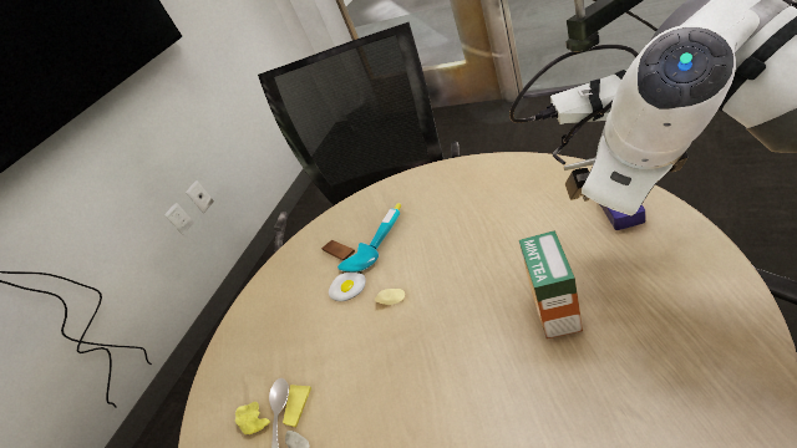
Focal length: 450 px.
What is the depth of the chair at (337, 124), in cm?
136.8
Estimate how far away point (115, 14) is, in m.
1.578
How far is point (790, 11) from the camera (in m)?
0.395
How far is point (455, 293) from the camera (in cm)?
77.7
